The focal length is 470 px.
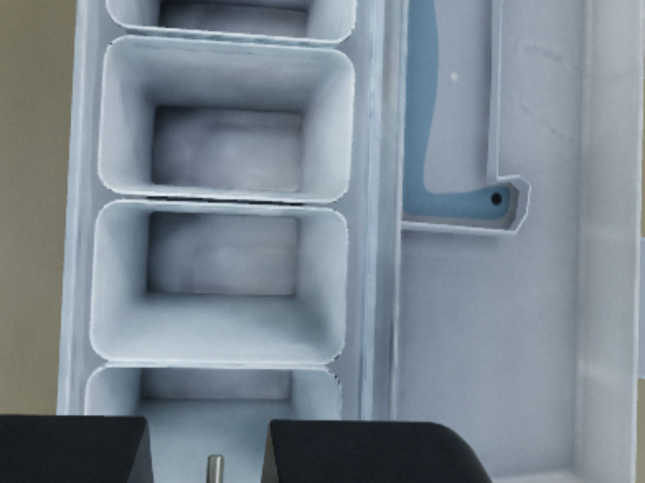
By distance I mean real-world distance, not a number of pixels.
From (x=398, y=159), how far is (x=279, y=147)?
10.2 cm

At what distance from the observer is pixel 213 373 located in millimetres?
257

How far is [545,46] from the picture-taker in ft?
0.694

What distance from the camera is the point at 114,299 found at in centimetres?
18.1

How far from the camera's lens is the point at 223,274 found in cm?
25.4

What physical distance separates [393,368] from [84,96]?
0.465ft

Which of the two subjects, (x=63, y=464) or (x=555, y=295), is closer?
(x=63, y=464)

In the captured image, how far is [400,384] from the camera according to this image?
0.200m

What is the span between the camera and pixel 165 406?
24.5cm

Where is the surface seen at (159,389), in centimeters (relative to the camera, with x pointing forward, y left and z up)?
(25.2, 9.0, -7.9)

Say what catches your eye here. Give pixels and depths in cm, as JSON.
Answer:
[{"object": "rectangular container", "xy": [155, 99], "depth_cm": 22.6}]

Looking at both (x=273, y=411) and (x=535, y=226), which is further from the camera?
(x=273, y=411)

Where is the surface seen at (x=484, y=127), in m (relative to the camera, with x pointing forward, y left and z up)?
(0.204, -0.067, 0.049)

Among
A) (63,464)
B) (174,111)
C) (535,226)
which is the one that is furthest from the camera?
(174,111)

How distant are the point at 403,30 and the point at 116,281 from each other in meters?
0.146

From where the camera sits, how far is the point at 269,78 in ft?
0.633

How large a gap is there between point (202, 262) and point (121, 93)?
0.355 feet

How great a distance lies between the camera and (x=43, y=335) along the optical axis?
0.241m
